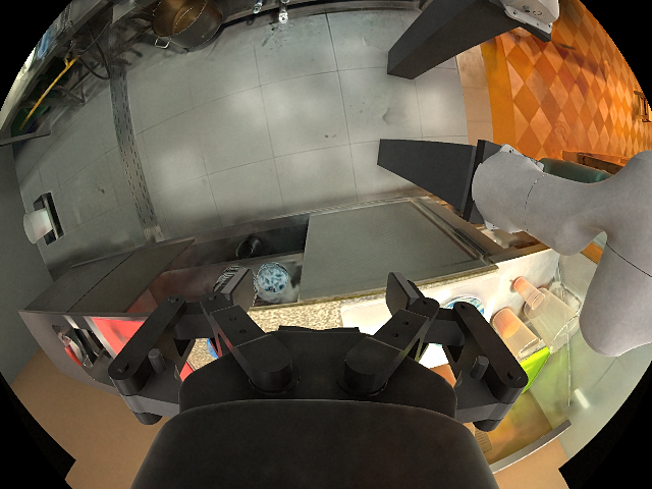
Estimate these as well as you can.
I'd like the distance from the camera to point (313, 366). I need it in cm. approximately 6.8cm
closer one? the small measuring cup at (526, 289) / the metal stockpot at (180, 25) the small measuring cup
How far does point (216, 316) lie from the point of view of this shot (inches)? approximately 3.1in
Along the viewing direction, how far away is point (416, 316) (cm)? approximately 8.5cm
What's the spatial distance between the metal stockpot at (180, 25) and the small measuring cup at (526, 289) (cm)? approximately 172.9cm
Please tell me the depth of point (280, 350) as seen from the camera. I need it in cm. approximately 6.2cm
